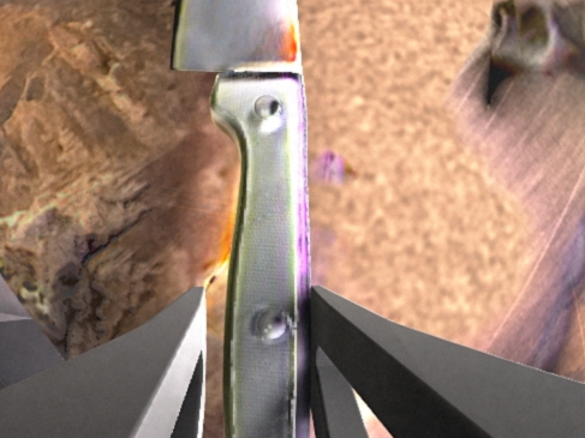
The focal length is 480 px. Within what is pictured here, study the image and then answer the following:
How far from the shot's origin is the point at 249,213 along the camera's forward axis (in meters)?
0.099

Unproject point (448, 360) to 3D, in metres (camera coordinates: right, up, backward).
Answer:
(0.018, -0.016, -0.053)

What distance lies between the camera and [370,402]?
0.061 metres

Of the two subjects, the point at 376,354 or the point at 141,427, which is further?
the point at 376,354

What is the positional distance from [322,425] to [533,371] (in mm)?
49

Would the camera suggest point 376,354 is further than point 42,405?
Yes

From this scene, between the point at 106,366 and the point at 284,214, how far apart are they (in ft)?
0.188

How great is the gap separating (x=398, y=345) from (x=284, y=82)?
0.218ft

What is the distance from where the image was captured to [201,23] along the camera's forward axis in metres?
0.112

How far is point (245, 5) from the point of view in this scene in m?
0.114

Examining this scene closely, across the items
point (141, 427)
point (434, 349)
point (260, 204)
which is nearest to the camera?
point (141, 427)

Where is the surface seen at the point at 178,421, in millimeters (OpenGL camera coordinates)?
(-20, -37, -81)

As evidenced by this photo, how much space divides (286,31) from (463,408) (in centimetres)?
9.9

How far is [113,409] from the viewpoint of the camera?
0.124 feet

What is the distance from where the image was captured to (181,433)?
0.260 ft

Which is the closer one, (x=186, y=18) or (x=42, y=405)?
(x=42, y=405)

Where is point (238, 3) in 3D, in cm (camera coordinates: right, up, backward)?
(-1.3, 5.5, -11.4)

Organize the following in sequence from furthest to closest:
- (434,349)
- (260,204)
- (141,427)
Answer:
(260,204)
(434,349)
(141,427)

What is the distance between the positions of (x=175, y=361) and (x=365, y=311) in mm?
35

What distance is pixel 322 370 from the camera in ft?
0.301

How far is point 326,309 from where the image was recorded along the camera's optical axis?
0.084 m

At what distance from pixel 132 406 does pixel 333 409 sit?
5.5cm

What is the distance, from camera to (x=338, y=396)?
0.289ft
